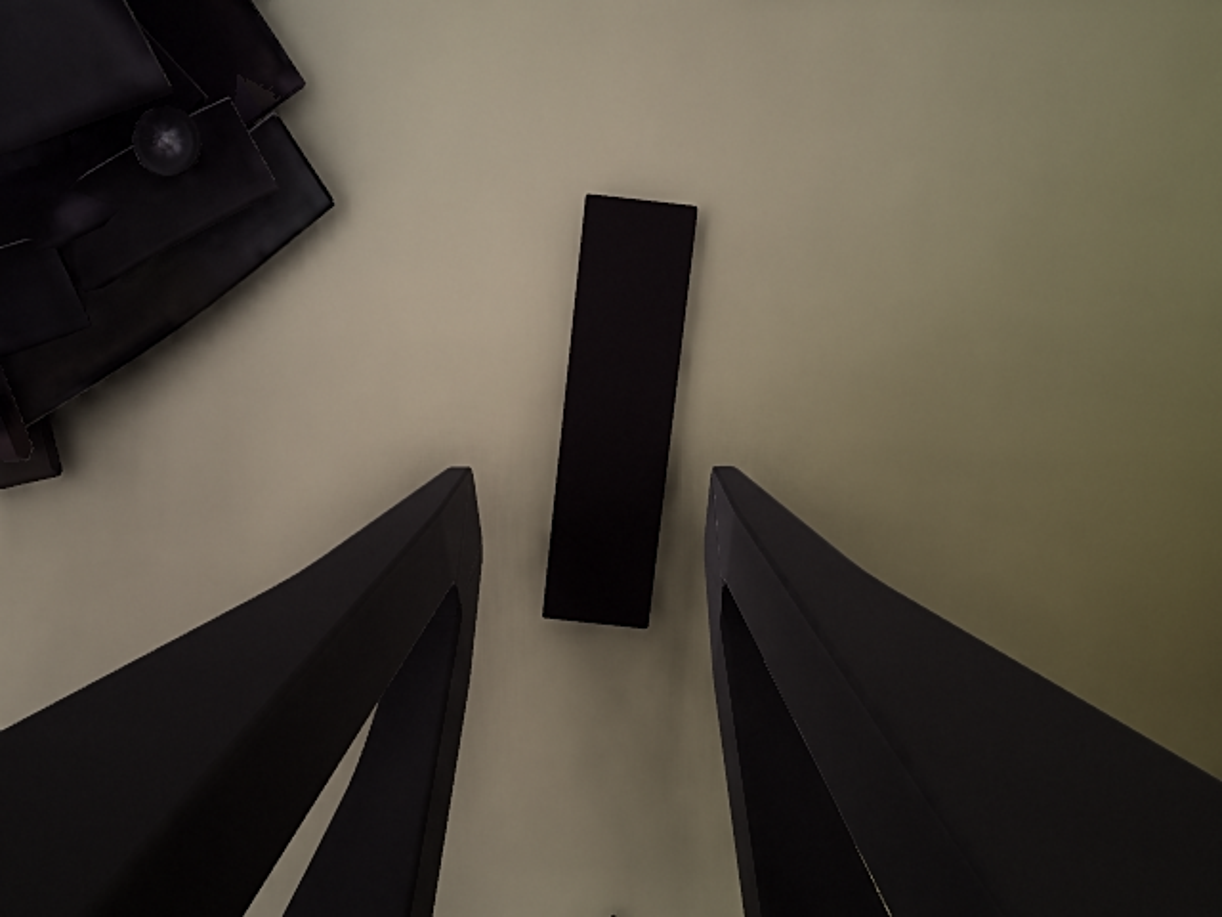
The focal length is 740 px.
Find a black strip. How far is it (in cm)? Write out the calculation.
Pixel: (592, 556)
Endpoints: (596, 624), (641, 200)
Size in the image = sqrt((641 - 596)^2 + (624 - 200)^2) = 426 px
Actual size: about 5.8 cm
Distance from the camera = focal length * actual size / size in the image = 740 * 5.8 / 426 = 10.1 cm
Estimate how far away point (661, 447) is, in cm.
10.0
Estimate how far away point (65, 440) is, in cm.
10.3
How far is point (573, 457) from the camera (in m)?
0.101
